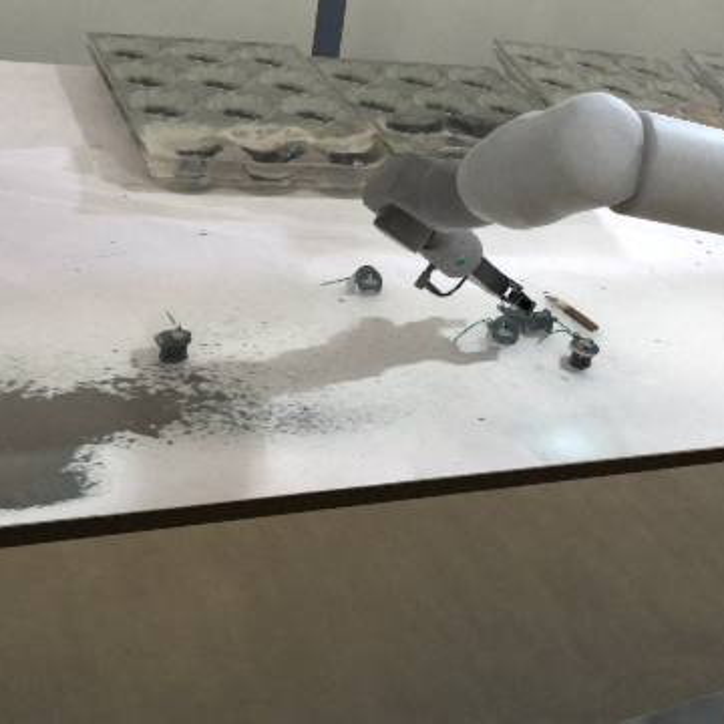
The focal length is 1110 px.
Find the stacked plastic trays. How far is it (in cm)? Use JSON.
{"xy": [228, 113], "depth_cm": 175.5}
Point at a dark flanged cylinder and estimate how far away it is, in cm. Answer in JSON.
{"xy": [169, 344], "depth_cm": 119.6}
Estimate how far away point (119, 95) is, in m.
1.655
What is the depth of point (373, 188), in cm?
112.4
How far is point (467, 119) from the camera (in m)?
1.907
